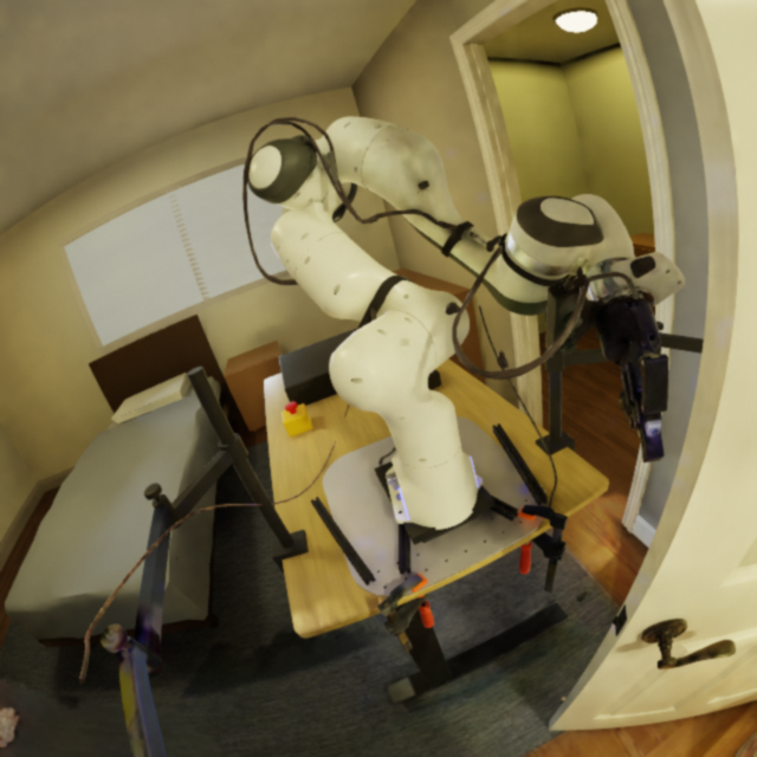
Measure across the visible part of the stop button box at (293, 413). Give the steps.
Physical size ≈ 10.1 cm
Endpoints: (289, 402), (301, 432)
Apparent size = √((301 - 289)² + (432 - 402)²) = 32 px
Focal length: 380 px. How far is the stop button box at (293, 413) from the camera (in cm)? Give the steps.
Depth = focal length × physical size / apparent size = 380 × 10.1 / 32 = 119.9 cm
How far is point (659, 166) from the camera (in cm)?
68.1
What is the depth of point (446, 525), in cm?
63.4
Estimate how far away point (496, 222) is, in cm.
156.8
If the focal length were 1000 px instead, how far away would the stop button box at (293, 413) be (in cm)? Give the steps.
Depth = focal length × physical size / apparent size = 1000 × 10.1 / 32 = 315.6 cm
